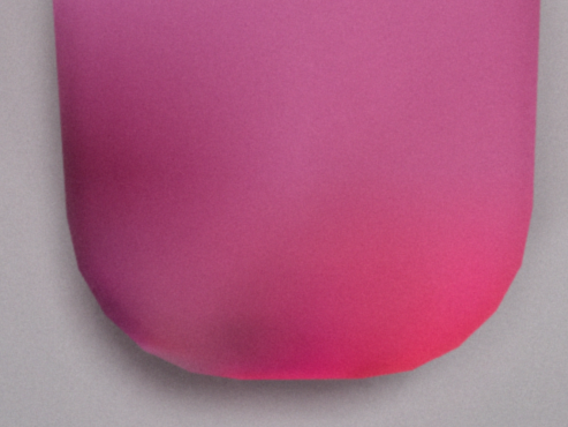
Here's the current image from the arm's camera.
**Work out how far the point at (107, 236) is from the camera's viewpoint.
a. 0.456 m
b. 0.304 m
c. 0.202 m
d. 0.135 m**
d

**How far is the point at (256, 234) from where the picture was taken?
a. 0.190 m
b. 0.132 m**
b

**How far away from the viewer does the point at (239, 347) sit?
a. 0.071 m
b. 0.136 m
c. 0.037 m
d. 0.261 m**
b

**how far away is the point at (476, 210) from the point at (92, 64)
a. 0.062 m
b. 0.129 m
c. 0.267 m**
a

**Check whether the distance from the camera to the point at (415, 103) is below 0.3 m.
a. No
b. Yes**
b

